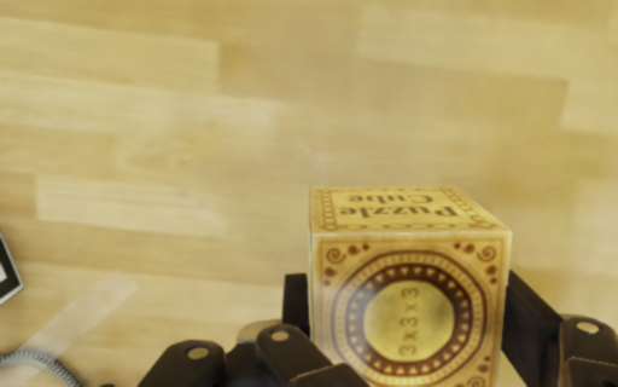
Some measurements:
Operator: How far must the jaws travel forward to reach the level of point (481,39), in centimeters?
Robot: 11.5 cm
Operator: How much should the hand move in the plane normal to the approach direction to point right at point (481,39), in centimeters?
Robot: right 6.1 cm and up 8.9 cm
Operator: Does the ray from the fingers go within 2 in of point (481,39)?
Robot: nope
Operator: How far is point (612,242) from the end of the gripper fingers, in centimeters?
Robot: 18.6 cm
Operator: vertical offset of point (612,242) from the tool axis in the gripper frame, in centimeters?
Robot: down 2.2 cm
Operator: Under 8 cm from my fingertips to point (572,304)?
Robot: nope
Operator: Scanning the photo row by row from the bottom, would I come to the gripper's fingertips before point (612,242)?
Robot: yep
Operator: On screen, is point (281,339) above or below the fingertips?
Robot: below
